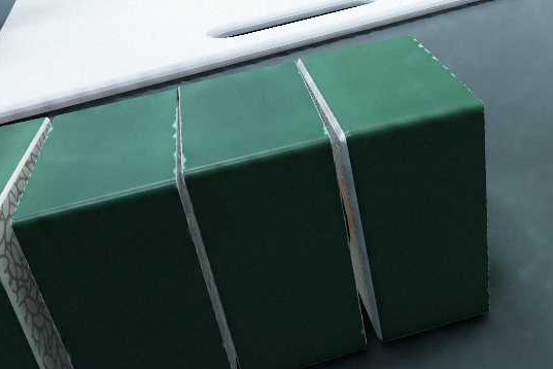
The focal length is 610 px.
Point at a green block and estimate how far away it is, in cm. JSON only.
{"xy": [291, 286], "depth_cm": 9.0}
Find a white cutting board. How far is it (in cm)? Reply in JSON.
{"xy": [165, 15], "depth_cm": 31.9}
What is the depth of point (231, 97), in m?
0.10
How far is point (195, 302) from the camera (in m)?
0.09
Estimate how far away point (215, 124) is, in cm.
9.3
